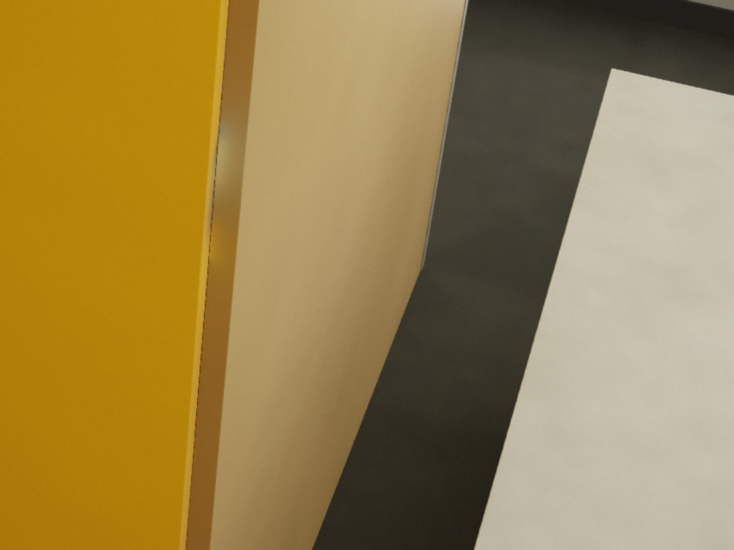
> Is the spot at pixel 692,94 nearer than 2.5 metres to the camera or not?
no
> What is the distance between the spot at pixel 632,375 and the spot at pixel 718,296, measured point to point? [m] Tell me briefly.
Looks like 0.26 metres.
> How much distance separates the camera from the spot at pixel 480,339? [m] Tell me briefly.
About 3.79 metres.
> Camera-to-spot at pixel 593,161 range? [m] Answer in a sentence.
It's roughly 3.03 metres from the lens.
